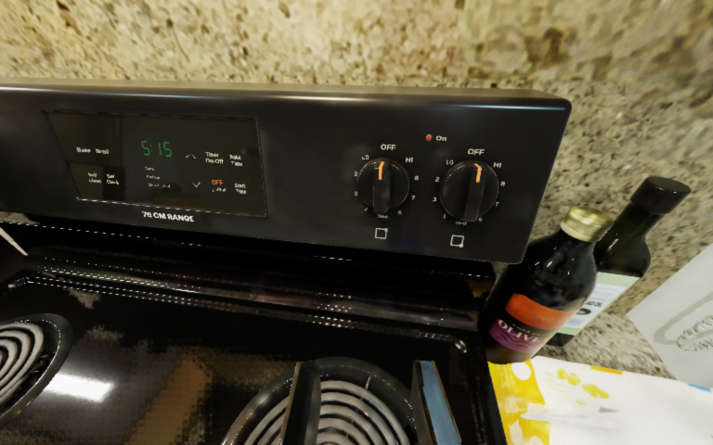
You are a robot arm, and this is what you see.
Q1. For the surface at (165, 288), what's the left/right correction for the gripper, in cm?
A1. 31 to the left

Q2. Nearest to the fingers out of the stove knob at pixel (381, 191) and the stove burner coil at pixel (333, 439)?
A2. stove knob

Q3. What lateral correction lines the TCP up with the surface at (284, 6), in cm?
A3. 7 to the left

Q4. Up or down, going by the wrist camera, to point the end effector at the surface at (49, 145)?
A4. up

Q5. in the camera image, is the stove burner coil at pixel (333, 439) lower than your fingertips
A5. yes

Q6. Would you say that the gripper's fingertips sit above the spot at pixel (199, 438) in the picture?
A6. yes

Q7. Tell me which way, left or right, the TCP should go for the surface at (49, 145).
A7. left

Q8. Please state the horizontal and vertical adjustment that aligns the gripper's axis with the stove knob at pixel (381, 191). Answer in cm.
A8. 2 to the right; 4 up

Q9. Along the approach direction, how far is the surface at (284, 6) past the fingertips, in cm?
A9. 22

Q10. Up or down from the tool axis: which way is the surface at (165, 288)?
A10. down

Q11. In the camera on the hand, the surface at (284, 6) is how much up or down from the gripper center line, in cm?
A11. 20 up

